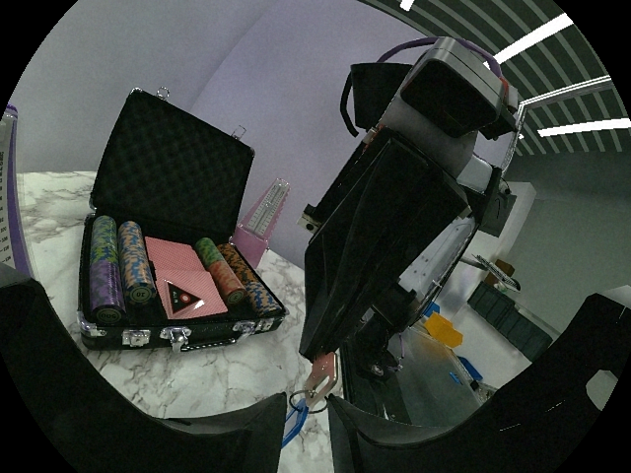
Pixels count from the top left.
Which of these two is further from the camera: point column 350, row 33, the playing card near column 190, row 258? Point column 350, row 33.
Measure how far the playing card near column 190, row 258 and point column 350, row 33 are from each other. Roughly 82.3 centimeters.
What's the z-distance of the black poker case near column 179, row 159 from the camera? Roughly 34.1 centimeters.
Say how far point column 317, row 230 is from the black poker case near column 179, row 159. Roughly 32.7 centimeters.
